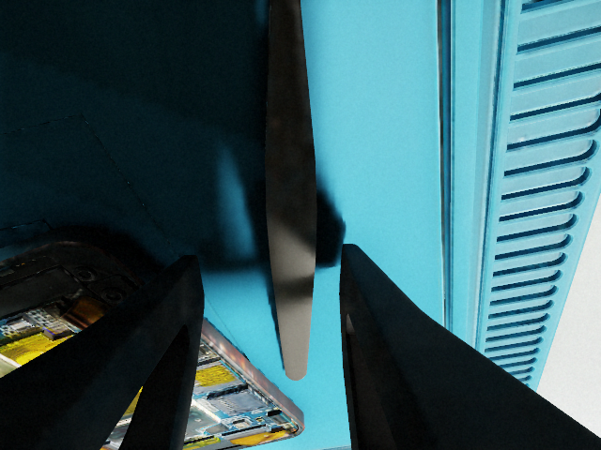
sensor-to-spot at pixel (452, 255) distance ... 9.7 centimetres.
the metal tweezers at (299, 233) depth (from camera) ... 8.1 centimetres.
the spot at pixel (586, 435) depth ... 3.7 centimetres.
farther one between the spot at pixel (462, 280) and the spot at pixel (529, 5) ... The spot at pixel (462, 280).
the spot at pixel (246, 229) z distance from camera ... 9.4 centimetres.
